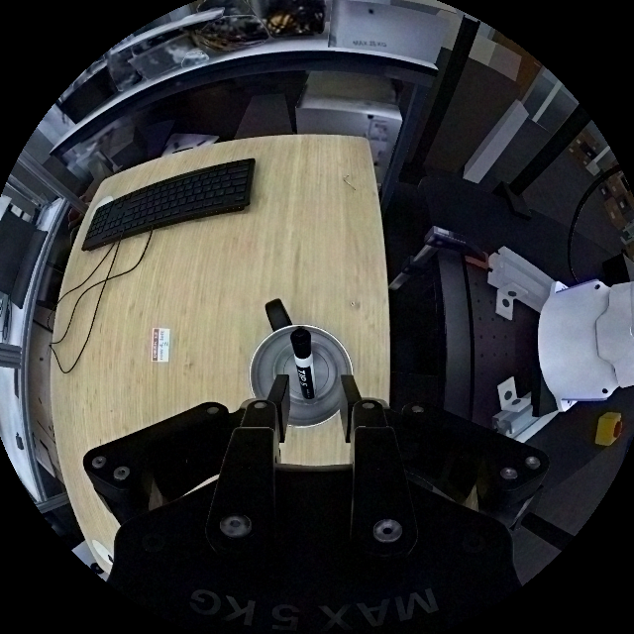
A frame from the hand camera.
| pixel (136, 360) observed depth | 30.3cm |
| the black keyboard @ (174, 208) depth (from camera) | 33.6cm |
| pixel (280, 356) distance from lens | 29.3cm |
| pixel (392, 145) z-depth | 61.6cm |
| pixel (325, 181) distance from viewpoint | 36.6cm |
| depth reading for pixel (112, 304) | 32.2cm |
| depth at pixel (285, 252) | 33.7cm |
